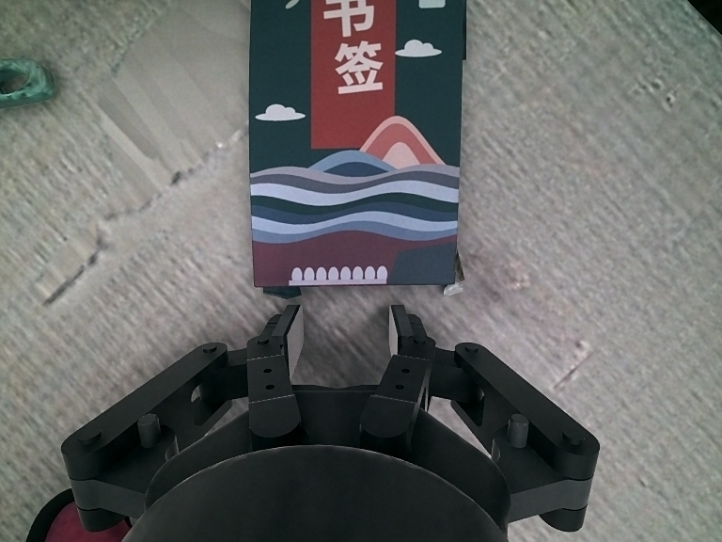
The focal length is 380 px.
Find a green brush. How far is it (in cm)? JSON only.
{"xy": [40, 87], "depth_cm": 18.2}
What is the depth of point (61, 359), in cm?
19.7
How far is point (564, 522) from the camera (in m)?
0.097
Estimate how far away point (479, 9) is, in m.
0.187
